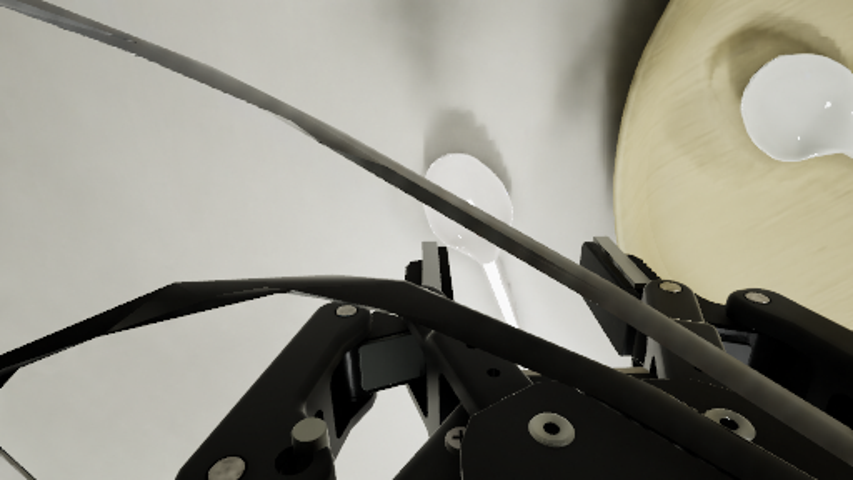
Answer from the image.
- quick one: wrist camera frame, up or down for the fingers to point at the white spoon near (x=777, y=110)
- Up, in the image.
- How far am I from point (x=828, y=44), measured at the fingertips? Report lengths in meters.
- Estimated at 0.149 m.
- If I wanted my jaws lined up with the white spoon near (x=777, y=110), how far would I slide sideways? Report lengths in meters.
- Best guess: 0.110 m right.
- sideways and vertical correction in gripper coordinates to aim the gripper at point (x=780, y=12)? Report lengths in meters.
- Move 0.104 m right and 0.081 m up.
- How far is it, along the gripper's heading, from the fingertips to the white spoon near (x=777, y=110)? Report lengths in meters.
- 0.041 m forward.
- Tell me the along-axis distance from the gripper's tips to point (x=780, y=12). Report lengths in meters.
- Close to 0.044 m.
